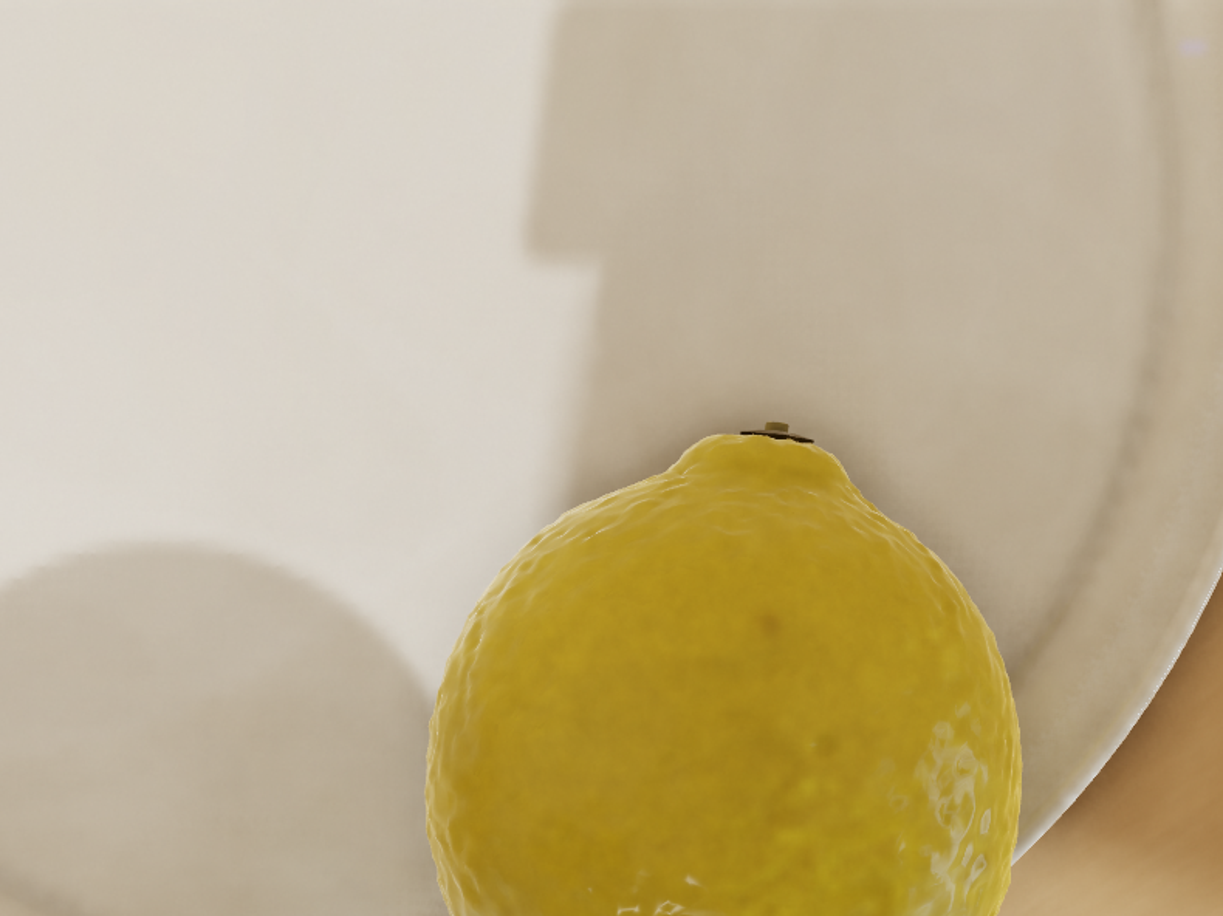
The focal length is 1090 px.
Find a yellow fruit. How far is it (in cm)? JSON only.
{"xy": [841, 822], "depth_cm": 9.9}
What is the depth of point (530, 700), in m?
0.105
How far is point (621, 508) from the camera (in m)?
0.117
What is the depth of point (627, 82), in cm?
16.1
